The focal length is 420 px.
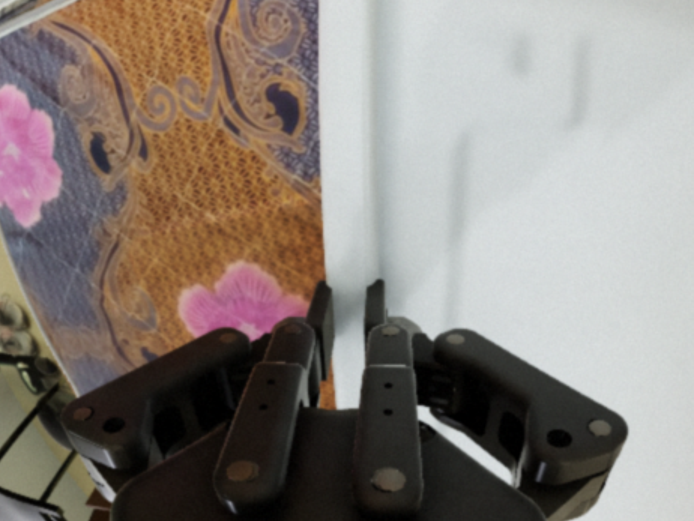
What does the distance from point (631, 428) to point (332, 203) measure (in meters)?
0.205

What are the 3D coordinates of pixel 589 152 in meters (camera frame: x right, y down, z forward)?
(0.091, -0.040, 0.137)

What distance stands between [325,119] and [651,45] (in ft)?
0.427

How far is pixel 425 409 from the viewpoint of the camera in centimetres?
18.6

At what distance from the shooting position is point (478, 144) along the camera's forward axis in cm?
14.0

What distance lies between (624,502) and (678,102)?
0.849 feet

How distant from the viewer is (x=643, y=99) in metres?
0.126

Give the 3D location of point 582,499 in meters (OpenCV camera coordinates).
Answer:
(0.050, 0.055, 0.074)

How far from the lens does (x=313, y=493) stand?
71mm

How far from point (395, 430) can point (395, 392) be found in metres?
0.012

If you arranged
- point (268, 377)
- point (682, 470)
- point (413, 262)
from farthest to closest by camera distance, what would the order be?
1. point (682, 470)
2. point (413, 262)
3. point (268, 377)

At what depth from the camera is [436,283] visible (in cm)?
16.2

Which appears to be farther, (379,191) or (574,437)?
(379,191)

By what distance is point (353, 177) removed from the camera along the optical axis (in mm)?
139

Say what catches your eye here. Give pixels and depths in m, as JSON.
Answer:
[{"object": "grey shoe", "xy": [12, 310], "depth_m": 1.301}]

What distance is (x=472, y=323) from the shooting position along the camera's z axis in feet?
0.549

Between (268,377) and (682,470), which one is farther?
(682,470)

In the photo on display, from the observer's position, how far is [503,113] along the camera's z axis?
135 mm
